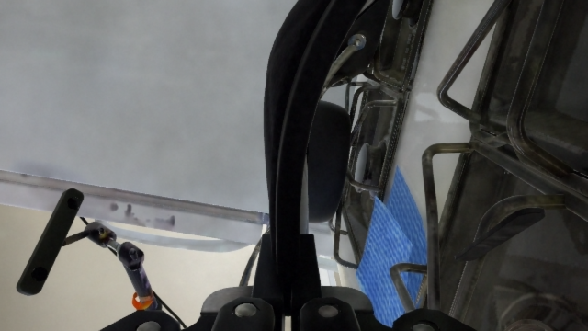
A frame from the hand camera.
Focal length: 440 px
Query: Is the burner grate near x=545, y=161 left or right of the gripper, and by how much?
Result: Right: 10.7 centimetres
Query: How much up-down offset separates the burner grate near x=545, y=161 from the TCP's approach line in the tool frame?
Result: Up: 1.8 centimetres
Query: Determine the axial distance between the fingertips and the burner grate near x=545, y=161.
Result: Approximately 5.4 centimetres
